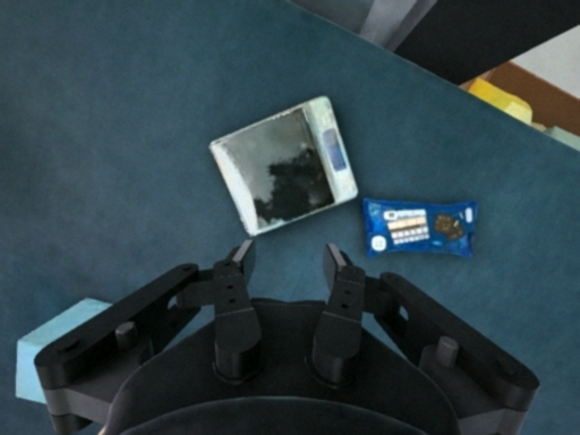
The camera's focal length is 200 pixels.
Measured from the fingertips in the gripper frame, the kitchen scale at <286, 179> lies 0.4 cm to the left, 5.2 cm up and 6.7 cm forward.
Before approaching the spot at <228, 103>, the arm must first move 6.3 cm to the left and 12.6 cm up.
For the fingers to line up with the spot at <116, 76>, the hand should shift 17.1 cm to the left.
